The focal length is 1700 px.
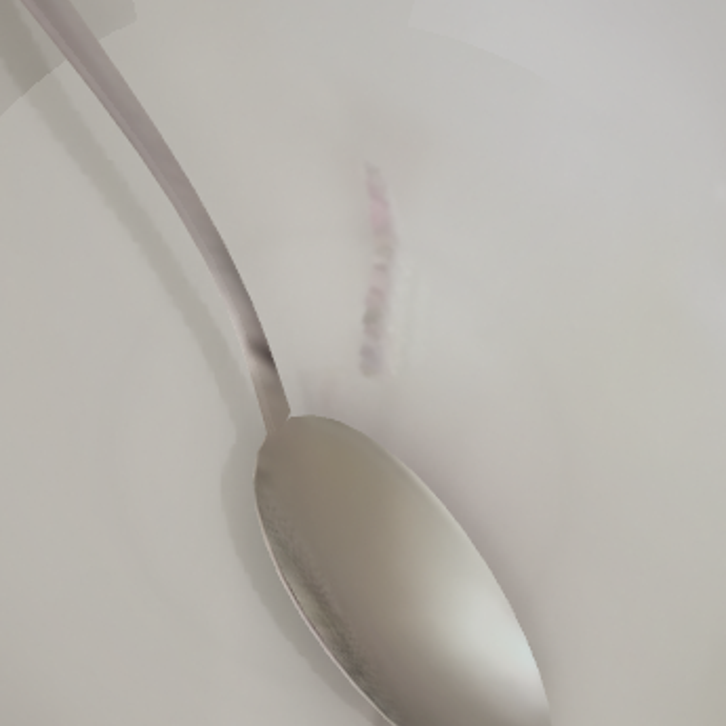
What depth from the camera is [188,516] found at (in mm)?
243

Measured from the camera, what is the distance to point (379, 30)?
25.7 cm

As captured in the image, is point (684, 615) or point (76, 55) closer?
point (76, 55)

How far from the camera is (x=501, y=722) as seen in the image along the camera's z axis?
23.6cm

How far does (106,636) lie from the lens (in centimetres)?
22.9

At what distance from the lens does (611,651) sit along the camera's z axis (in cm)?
24.6

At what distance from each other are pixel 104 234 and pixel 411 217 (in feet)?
0.159

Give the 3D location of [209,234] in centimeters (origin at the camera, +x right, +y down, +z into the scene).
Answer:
(-2.0, -1.7, 22.2)

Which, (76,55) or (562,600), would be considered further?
(562,600)

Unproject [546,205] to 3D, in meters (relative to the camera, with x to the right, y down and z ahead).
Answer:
(0.028, -0.024, 0.265)

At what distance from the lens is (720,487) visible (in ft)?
0.833

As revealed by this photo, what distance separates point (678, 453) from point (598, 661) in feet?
0.113

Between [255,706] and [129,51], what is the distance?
9.4 centimetres

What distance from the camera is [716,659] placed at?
24.2 centimetres

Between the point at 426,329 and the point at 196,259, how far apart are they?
0.037m

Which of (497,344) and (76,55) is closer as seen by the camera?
(76,55)

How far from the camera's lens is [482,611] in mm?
243
